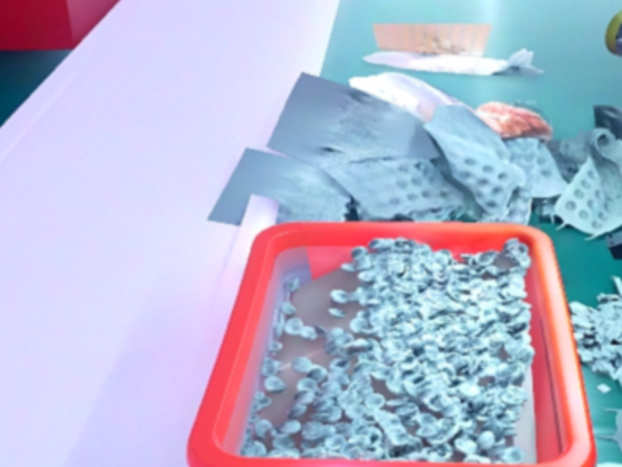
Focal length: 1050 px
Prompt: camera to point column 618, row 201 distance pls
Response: It's about 153 cm away.

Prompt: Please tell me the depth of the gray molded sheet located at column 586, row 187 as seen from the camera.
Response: Approximately 151 cm.

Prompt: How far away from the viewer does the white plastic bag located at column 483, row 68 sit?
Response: Its depth is about 207 cm.

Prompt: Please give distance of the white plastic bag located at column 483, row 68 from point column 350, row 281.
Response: They're about 102 cm apart.

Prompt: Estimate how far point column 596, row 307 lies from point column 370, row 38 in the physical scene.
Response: About 118 cm, straight-line.

